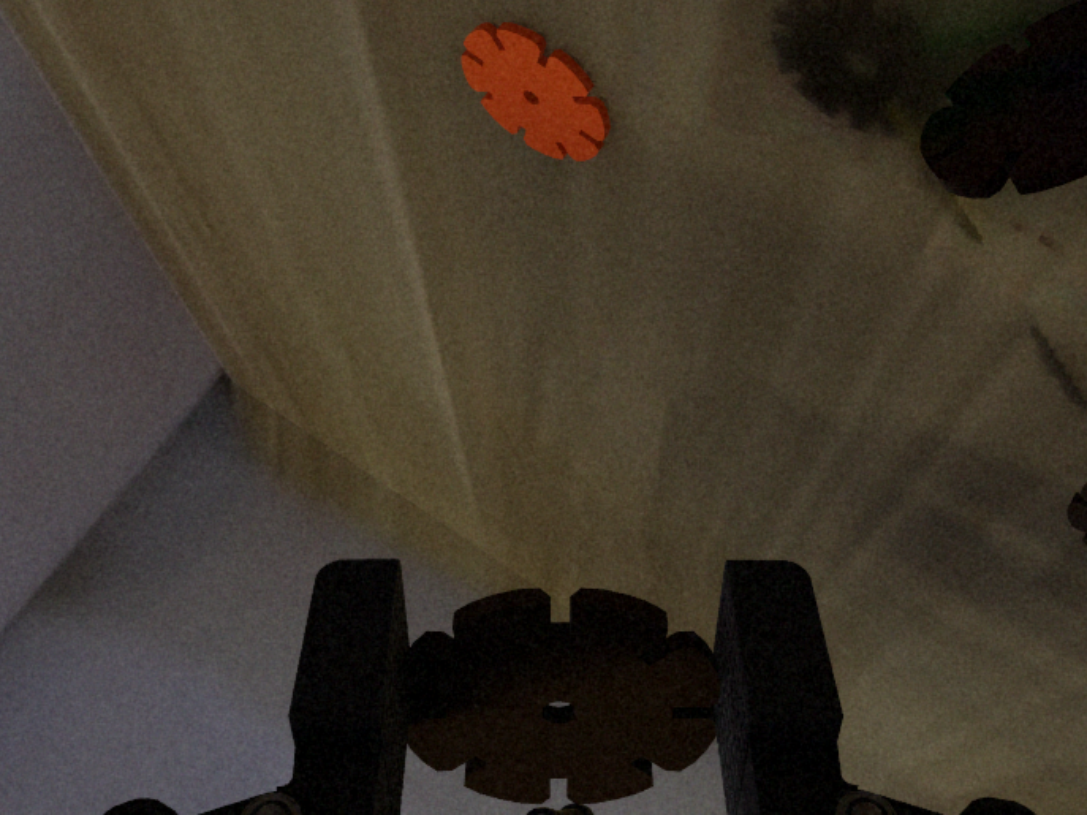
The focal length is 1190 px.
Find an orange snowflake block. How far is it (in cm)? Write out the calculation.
Location: (508, 98)
Edge pixels: (473, 28), (598, 153)
Apparent span = √((598 - 473)² + (153 - 28)²) = 177 px
Physical span ≈ 3.3 cm
Distance from the camera = focal length · physical span / apparent span = 1190 · 3.3 / 177 = 22.2 cm
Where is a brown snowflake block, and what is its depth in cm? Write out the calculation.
Location: (663, 681)
Edge pixels: (407, 695), (717, 695)
Apparent span = 717 - 407 = 310 px
Physical span ≈ 3.0 cm
Distance from the camera = focal length · physical span / apparent span = 1190 · 3.0 / 310 = 11.5 cm
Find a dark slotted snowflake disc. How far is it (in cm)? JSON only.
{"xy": [1003, 108], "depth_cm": 13.4}
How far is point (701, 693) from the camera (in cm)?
11.5
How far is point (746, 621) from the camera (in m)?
0.106
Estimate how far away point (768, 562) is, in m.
0.112
